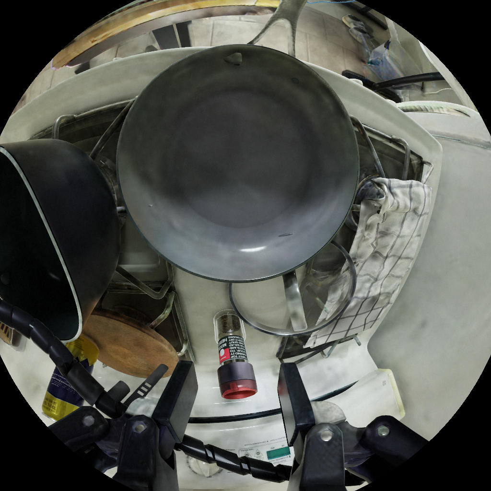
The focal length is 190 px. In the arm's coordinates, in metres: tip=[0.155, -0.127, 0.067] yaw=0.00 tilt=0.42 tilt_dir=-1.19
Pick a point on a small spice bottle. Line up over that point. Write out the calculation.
Small spice bottle: at (233, 377)
Spot straight below the gripper: (222, 266)
Offset right in the picture ≈ -0.001 m
Offset up in the picture ≈ -0.098 m
Picture right, in the arm's axes = (cos(yaw), sin(yaw)) = (cos(0.00), sin(0.00)) = (1.000, 0.000)
Picture up, in the arm's axes = (-sin(yaw), cos(yaw)) = (0.000, 1.000)
Move = offset right × picture right + offset up × picture up = -0.001 × (1.000, 0.000) + (-0.098) × (0.000, 1.000) = (-0.001, -0.098) m
Goal = tip + move = (0.155, -0.127) + (-0.001, -0.098) = (0.154, -0.225) m
Length of the move = √((-0.001)² + (-0.098)²) = 0.098 m
Lined up already (within 0.02 m)? 0.098 ≥ 0.02, so no
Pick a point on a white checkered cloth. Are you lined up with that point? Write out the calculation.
White checkered cloth: at (376, 243)
Spot straight below the gripper: (222, 266)
Offset right in the picture ≈ 0.189 m
Offset up in the picture ≈ 0.007 m
Picture right, in the arm's axes = (cos(yaw), sin(yaw)) = (cos(0.00), sin(0.00)) = (1.000, 0.000)
Picture up, in the arm's axes = (-sin(yaw), cos(yaw)) = (0.000, 1.000)
Move = offset right × picture right + offset up × picture up = 0.189 × (1.000, 0.000) + 0.007 × (0.000, 1.000) = (0.189, 0.007) m
Goal = tip + move = (0.155, -0.127) + (0.189, 0.007) = (0.344, -0.120) m
Length of the move = √(0.189² + 0.007²) = 0.189 m
Lined up (within 0.02 m)? 0.189 ≥ 0.02, so no
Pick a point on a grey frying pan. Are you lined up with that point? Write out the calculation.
Grey frying pan: at (214, 178)
Spot straight below the gripper: (222, 266)
Offset right in the picture ≈ -0.002 m
Offset up in the picture ≈ 0.075 m
Picture right, in the arm's axes = (cos(yaw), sin(yaw)) = (cos(0.00), sin(0.00)) = (1.000, 0.000)
Picture up, in the arm's axes = (-sin(yaw), cos(yaw)) = (0.000, 1.000)
Move = offset right × picture right + offset up × picture up = -0.002 × (1.000, 0.000) + 0.075 × (0.000, 1.000) = (-0.002, 0.075) m
Goal = tip + move = (0.155, -0.127) + (-0.002, 0.075) = (0.153, -0.052) m
Length of the move = √((-0.002)² + 0.075²) = 0.075 m
Lined up (within 0.02 m)? 0.075 ≥ 0.02, so no
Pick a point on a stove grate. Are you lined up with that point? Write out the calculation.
Stove grate: at (370, 146)
Spot straight below the gripper: (222, 266)
Offset right in the picture ≈ 0.153 m
Offset up in the picture ≈ 0.119 m
Picture right, in the arm's axes = (cos(yaw), sin(yaw)) = (cos(0.00), sin(0.00)) = (1.000, 0.000)
Picture up, in the arm's axes = (-sin(yaw), cos(yaw)) = (0.000, 1.000)
Move = offset right × picture right + offset up × picture up = 0.153 × (1.000, 0.000) + 0.119 × (0.000, 1.000) = (0.153, 0.119) m
Goal = tip + move = (0.155, -0.127) + (0.153, 0.119) = (0.308, -0.008) m
Length of the move = √(0.153² + 0.119²) = 0.194 m
Lined up (within 0.02 m)? 0.194 ≥ 0.02, so no
